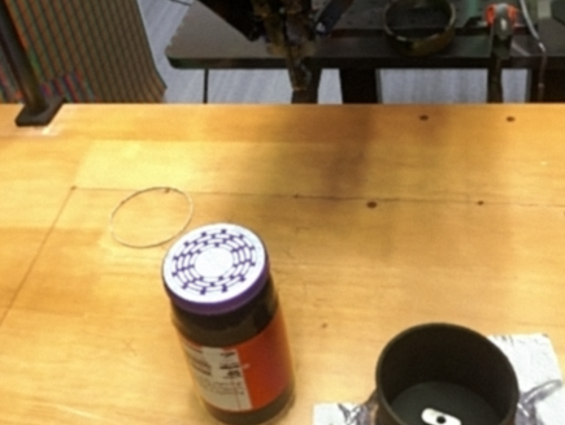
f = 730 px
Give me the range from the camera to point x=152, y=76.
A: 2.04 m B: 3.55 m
A
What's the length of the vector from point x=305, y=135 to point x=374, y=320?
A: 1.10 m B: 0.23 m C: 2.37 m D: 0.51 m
B
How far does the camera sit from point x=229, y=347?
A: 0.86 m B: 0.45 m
B
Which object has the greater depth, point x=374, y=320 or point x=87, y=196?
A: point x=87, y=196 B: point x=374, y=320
A
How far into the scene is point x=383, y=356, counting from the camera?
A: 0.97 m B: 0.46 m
B
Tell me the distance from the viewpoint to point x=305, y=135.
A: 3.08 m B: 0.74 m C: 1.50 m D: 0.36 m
B
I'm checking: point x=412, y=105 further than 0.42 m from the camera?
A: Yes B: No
A
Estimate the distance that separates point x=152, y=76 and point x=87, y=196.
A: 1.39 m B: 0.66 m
A
